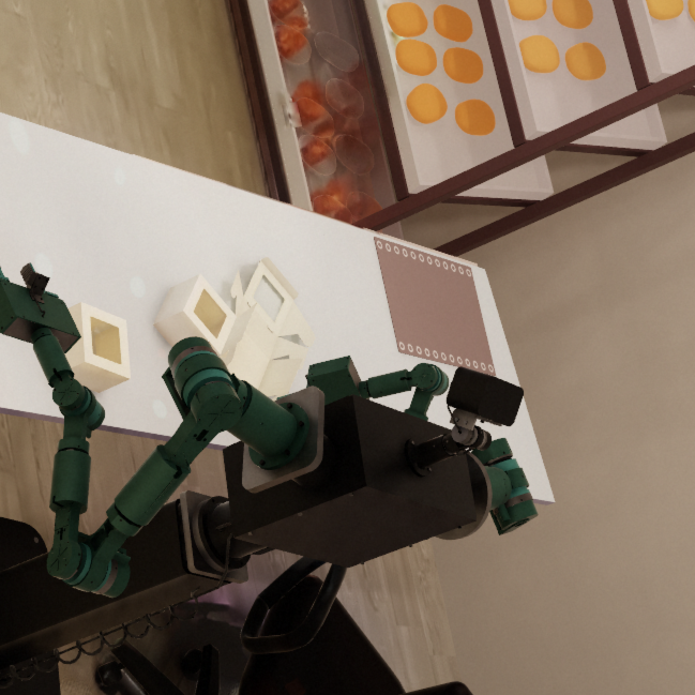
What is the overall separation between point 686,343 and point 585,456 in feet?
1.450

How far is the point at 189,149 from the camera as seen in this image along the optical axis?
6069mm

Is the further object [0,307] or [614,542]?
[614,542]

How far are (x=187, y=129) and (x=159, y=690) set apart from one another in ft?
5.913

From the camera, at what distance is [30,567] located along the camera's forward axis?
4.006 metres

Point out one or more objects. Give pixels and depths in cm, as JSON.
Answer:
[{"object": "black office chair", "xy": [349, 683], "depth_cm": 497.8}, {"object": "cream window box", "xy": [200, 300], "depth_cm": 425.2}, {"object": "reddish-brown place mat", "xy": [431, 331], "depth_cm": 511.0}]

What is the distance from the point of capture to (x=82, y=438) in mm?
3468

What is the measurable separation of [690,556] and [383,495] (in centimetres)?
255.4

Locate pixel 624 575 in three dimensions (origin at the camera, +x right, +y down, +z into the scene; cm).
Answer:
(77.2, 63.5, 599.2)

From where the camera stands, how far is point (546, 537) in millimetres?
6156

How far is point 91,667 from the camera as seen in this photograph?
16.382 ft

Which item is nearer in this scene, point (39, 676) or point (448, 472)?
point (448, 472)

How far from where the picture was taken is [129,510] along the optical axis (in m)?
3.333

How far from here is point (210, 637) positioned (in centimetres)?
538.6

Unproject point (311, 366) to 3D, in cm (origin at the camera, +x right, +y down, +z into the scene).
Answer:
(-7.3, 3.8, 429.8)

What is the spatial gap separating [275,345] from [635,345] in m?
1.805

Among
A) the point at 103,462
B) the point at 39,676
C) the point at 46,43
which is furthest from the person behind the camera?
the point at 46,43

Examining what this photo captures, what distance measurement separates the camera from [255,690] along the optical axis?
4.723m
